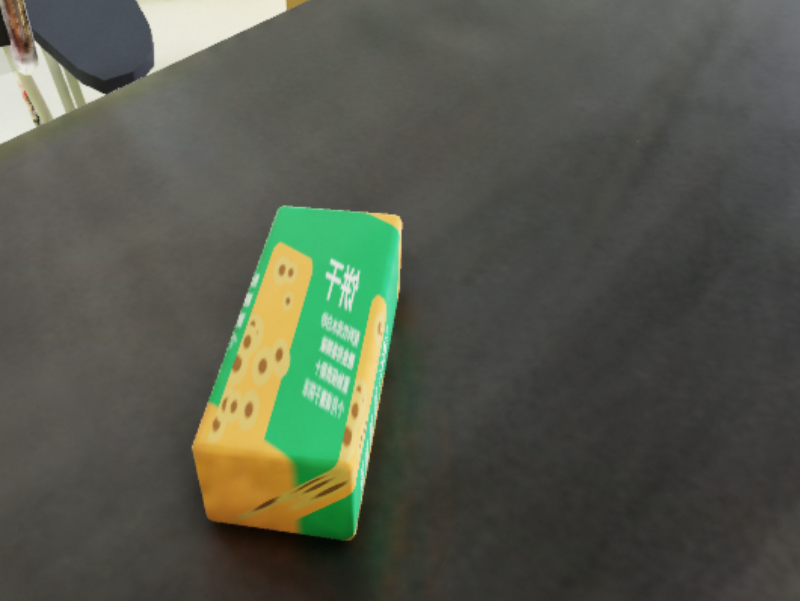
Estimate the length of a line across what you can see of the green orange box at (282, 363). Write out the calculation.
Physical span ≈ 6.0 cm
Opposite edges: (225, 353), (383, 382)
Apparent span = √((383 - 225)² + (382 - 353)²) = 161 px
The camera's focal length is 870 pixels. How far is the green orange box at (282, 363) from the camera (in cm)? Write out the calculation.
Depth = focal length × physical span / apparent span = 870 × 6.0 / 161 = 32.4 cm
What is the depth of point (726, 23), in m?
0.543
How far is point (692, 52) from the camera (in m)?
0.519
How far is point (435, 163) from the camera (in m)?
0.450
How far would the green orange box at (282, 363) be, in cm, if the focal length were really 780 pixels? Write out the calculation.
Depth = focal length × physical span / apparent span = 780 × 6.0 / 161 = 29.1 cm
